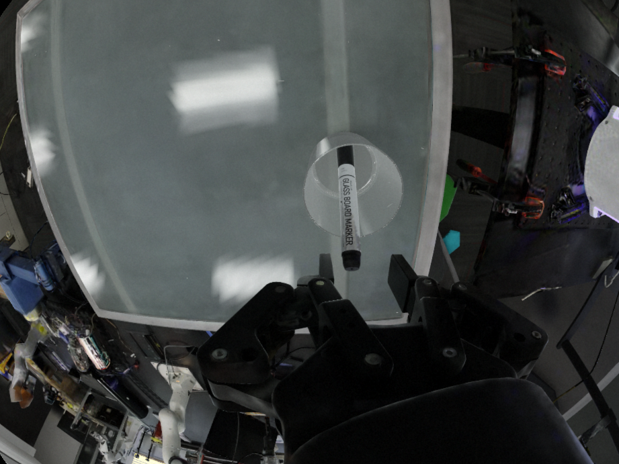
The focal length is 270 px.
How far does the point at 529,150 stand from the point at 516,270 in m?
0.216

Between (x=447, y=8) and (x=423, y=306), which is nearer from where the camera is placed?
(x=423, y=306)

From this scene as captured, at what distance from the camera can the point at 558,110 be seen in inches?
8.90

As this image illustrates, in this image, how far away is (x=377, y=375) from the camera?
0.212 ft

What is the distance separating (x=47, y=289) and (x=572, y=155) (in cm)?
149.0

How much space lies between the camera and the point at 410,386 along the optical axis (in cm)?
6.5

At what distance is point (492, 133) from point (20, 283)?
1.863 m

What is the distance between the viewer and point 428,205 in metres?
0.301

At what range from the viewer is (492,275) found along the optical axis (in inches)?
14.56

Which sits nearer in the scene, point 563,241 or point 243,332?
point 243,332

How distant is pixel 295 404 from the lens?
0.200ft

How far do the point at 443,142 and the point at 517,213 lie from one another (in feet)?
0.601

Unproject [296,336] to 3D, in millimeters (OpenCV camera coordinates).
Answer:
(-62, 490, 1182)

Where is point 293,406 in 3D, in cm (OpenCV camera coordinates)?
(-0.5, 4.7, 6.0)

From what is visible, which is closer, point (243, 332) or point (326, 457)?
point (326, 457)

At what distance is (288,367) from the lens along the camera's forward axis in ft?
4.348

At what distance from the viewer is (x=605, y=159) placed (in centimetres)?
18.4

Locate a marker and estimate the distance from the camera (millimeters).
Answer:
[351,203], 219 millimeters
